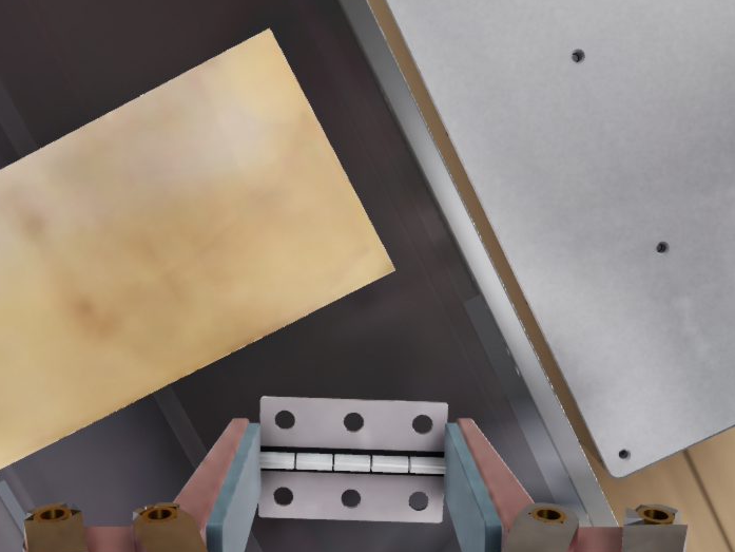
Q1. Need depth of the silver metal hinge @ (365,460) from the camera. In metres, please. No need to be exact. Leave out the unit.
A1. 0.19

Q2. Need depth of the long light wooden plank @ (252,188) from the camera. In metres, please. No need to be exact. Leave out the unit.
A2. 0.22

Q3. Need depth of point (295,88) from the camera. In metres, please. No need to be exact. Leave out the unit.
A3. 0.22

